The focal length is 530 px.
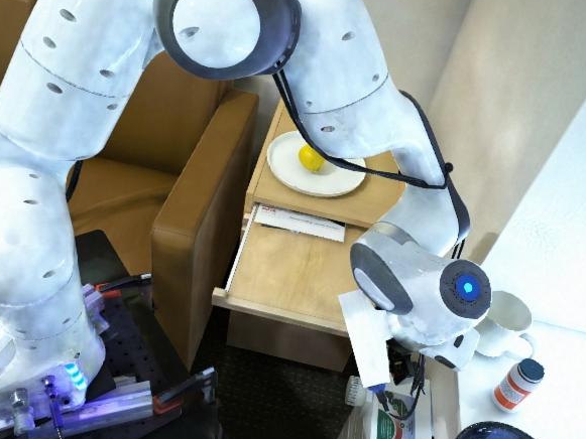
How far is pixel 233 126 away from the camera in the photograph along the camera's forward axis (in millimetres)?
1534

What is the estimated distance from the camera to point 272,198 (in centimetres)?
127.9

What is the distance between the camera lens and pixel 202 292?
59.05 inches

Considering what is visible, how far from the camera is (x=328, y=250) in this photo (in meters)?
1.239

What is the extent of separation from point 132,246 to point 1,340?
0.767 metres

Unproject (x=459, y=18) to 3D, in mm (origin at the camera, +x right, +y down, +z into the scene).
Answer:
(514, -622, 1634)

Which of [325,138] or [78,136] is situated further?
[325,138]

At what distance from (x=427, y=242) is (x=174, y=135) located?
1.142 meters

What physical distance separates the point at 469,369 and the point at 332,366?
2.516 ft

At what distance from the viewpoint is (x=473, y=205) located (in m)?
1.128

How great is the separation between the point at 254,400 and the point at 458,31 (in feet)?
4.344

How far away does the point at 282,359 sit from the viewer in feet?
5.856

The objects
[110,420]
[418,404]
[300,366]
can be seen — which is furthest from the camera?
[300,366]

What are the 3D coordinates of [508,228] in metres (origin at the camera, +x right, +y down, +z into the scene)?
(0.378, 0.015, 0.933)

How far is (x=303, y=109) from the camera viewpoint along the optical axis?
0.528m

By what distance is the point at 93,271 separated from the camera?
1036 mm

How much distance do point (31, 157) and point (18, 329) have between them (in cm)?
24.0

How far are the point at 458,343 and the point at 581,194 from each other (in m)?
0.341

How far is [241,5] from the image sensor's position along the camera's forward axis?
1.310 feet

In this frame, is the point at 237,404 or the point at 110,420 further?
the point at 237,404

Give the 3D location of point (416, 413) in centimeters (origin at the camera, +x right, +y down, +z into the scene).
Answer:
(24.7, 39.0, 107.3)

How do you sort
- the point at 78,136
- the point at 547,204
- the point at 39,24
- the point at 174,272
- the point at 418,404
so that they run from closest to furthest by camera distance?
the point at 39,24 → the point at 78,136 → the point at 547,204 → the point at 418,404 → the point at 174,272

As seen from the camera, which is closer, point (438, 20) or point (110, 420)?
point (110, 420)
